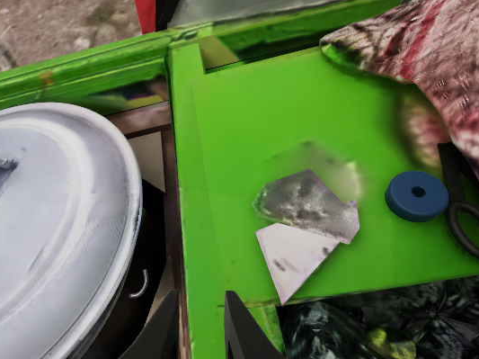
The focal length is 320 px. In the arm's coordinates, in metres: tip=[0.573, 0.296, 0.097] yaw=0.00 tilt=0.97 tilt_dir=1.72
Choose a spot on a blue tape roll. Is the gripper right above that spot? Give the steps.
Blue tape roll: at (424, 199)
Going straight down, the gripper lands at: (233, 333)
Gap right in the image ≈ 0.120 m
Gap up in the image ≈ 0.071 m
Image right, in the arm's axes = (cos(yaw), sin(yaw)) = (cos(0.00), sin(0.00)) = (1.000, 0.000)
Image up, in the arm's axes = (-sin(yaw), cos(yaw)) = (0.000, 1.000)
Move = gap right · image right + gap up · image up = 0.120 · (1.000, 0.000) + 0.071 · (0.000, 1.000) = (0.120, 0.071) m
Goal = tip + move = (0.573, 0.296) + (0.120, 0.071) = (0.693, 0.367) m
Length of the move = √(0.120² + 0.071²) = 0.139 m
Lined up (within 0.02 m)? 0.139 ≥ 0.02, so no
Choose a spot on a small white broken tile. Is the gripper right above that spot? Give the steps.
Small white broken tile: at (288, 246)
Going straight down, the gripper lands at: (233, 333)
Gap right in the image ≈ 0.038 m
Gap up in the image ≈ 0.049 m
Image right, in the arm's axes = (cos(yaw), sin(yaw)) = (cos(0.00), sin(0.00)) = (1.000, 0.000)
Image up, in the arm's axes = (-sin(yaw), cos(yaw)) = (0.000, 1.000)
Move = gap right · image right + gap up · image up = 0.038 · (1.000, 0.000) + 0.049 · (0.000, 1.000) = (0.038, 0.049) m
Goal = tip + move = (0.573, 0.296) + (0.038, 0.049) = (0.611, 0.345) m
Length of the move = √(0.038² + 0.049²) = 0.062 m
Lined up (within 0.02 m)? 0.062 ≥ 0.02, so no
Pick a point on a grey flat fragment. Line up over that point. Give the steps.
Grey flat fragment: at (297, 203)
Going straight down, the gripper lands at: (233, 333)
Gap right in the image ≈ 0.047 m
Gap up in the image ≈ 0.078 m
Image right, in the arm's axes = (cos(yaw), sin(yaw)) = (cos(0.00), sin(0.00)) = (1.000, 0.000)
Image up, in the arm's axes = (-sin(yaw), cos(yaw)) = (0.000, 1.000)
Move = gap right · image right + gap up · image up = 0.047 · (1.000, 0.000) + 0.078 · (0.000, 1.000) = (0.047, 0.078) m
Goal = tip + move = (0.573, 0.296) + (0.047, 0.078) = (0.620, 0.374) m
Length of the move = √(0.047² + 0.078²) = 0.091 m
Lined up to begin with (within 0.02 m)? 0.091 ≥ 0.02, so no
